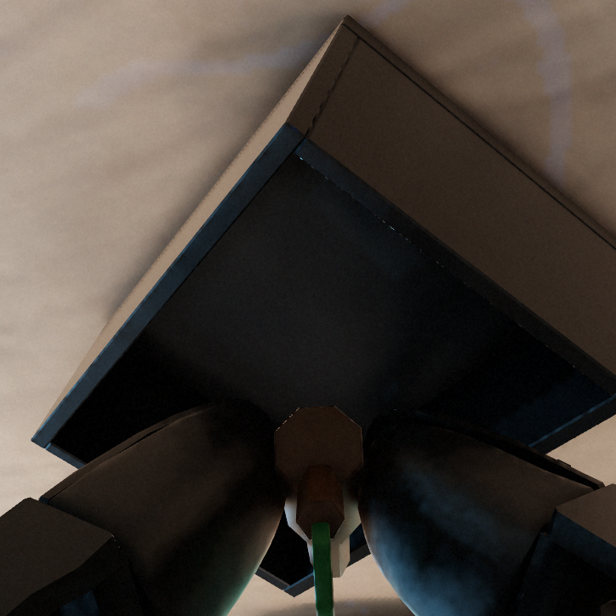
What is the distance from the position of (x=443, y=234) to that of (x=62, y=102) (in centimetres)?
7.6

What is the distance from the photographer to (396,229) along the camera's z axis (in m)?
0.107

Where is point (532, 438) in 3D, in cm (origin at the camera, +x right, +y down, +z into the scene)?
(3.3, 1.9, 12.6)

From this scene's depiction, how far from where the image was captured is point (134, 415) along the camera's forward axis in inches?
6.72

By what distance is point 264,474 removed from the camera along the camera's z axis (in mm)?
105

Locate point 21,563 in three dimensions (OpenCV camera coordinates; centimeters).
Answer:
(-2.8, 2.5, 8.4)

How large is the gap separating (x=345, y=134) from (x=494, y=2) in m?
0.031

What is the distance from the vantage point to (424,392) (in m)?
0.165

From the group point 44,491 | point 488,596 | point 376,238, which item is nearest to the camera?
point 488,596

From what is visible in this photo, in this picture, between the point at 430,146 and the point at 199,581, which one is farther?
the point at 430,146

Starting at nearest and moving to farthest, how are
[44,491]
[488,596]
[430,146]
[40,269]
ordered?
[488,596]
[430,146]
[40,269]
[44,491]

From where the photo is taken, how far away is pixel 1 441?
22.2 centimetres

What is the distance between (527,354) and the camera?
14.3 centimetres

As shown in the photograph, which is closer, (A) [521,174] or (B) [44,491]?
(A) [521,174]

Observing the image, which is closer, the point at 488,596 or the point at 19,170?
the point at 488,596

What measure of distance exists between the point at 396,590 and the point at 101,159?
9.2cm

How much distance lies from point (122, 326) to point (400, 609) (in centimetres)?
13.3

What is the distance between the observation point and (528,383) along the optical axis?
0.449 ft

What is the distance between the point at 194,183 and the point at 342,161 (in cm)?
5.4

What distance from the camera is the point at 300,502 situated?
99 mm

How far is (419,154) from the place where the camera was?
115 mm

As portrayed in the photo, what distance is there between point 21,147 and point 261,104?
48 millimetres

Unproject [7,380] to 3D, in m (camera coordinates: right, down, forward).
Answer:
(-0.070, 0.017, 0.204)
